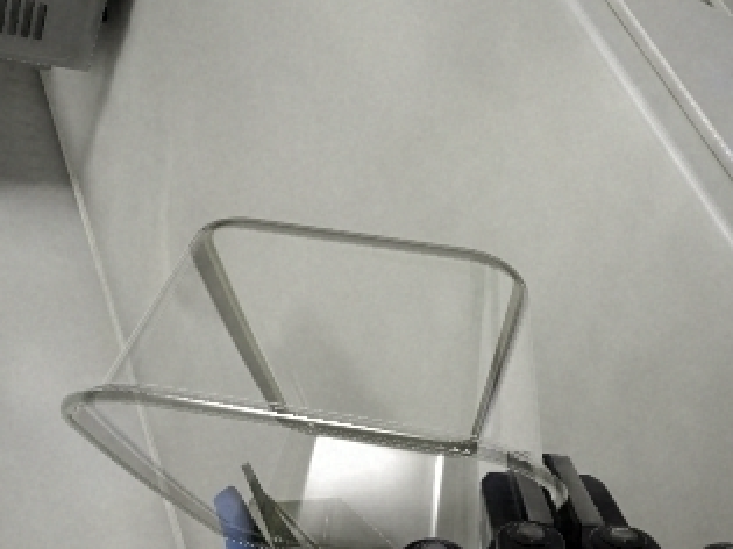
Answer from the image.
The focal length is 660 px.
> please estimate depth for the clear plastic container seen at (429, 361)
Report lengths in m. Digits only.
0.131
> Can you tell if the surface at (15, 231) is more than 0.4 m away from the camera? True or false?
true
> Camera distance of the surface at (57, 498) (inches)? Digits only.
24.0
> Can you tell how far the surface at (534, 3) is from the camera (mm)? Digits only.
285
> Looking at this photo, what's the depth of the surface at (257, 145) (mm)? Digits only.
479
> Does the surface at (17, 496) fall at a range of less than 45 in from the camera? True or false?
true
